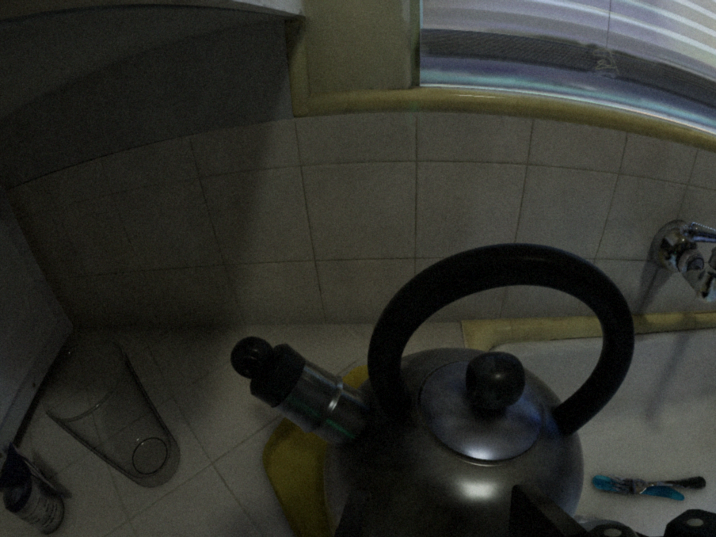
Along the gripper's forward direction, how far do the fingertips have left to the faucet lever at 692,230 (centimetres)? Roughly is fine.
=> 16 centimetres or so.
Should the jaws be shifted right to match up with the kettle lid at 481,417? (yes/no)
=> Yes
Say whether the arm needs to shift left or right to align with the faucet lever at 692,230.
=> Pretty sure it's right.
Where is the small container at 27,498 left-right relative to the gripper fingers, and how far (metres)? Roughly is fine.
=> That's 0.36 metres left.
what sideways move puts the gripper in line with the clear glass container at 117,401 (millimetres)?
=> From here, 215 millimetres left.
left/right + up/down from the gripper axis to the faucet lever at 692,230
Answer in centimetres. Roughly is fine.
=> Move 28 centimetres right and 16 centimetres up.
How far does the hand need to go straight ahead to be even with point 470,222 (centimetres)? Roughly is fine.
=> About 26 centimetres.
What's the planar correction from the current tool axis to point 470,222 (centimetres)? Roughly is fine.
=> It's 7 centimetres right and 18 centimetres up.
